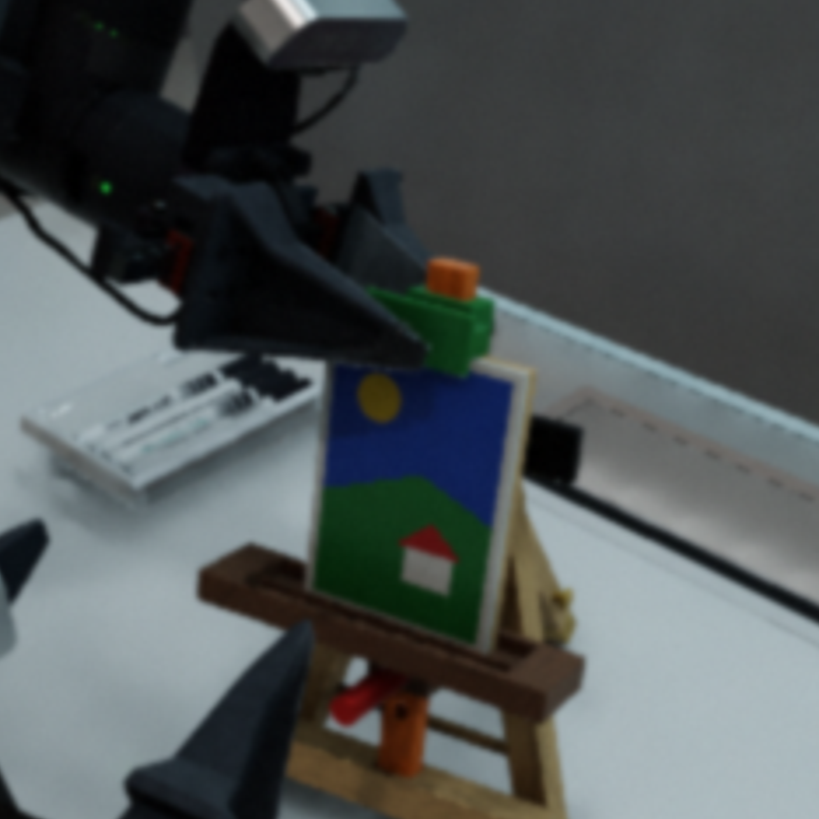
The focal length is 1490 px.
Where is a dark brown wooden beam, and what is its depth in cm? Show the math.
Pixel: (533, 673)
Edge pixels: (199, 573), (569, 699)
Apparent size = √((569 − 199)² + (699 − 573)²) = 391 px
Physical size ≈ 15.3 cm
Distance from the camera = focal length × physical size / apparent size = 1490 × 15.3 / 391 = 58.3 cm
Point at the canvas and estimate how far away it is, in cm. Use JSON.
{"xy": [376, 530], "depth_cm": 55.7}
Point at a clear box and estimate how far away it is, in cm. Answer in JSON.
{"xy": [166, 481], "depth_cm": 81.6}
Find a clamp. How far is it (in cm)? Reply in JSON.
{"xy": [470, 337], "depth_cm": 51.2}
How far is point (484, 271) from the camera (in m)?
0.988
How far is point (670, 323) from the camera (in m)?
0.900
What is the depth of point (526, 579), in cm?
57.8
